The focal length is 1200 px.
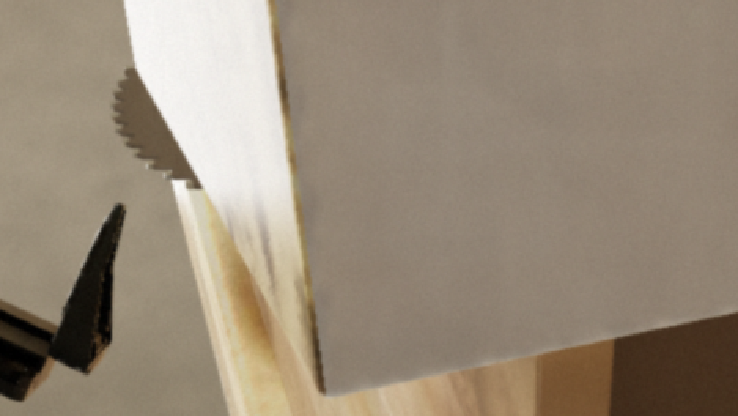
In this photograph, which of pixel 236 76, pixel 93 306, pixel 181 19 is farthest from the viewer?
pixel 93 306

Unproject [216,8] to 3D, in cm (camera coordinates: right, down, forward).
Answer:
(-1.8, -2.3, 13.9)

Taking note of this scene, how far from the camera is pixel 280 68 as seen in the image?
9.8cm

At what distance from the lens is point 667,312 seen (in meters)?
0.115

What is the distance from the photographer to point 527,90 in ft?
0.343

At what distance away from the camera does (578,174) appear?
0.108 meters

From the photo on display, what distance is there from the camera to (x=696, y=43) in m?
0.107

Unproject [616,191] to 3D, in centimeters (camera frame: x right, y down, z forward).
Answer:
(2.2, -0.1, 11.0)

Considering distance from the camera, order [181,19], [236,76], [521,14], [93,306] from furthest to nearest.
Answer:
[93,306]
[181,19]
[236,76]
[521,14]

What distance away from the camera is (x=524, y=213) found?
4.25 inches

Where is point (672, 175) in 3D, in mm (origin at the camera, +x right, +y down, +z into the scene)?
(27, -3, 111)

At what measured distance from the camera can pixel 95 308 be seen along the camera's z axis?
56.2 centimetres

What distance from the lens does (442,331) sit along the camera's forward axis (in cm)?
10.9

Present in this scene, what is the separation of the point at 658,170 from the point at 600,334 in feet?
0.053

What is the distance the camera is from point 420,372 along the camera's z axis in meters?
0.110

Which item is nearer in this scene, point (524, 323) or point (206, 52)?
point (524, 323)

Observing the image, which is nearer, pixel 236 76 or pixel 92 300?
pixel 236 76

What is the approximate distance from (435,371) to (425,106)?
25mm

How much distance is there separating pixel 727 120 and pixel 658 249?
0.013 m

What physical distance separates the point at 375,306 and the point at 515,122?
0.066 feet

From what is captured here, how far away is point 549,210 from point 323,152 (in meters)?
0.022

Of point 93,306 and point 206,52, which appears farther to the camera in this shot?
point 93,306
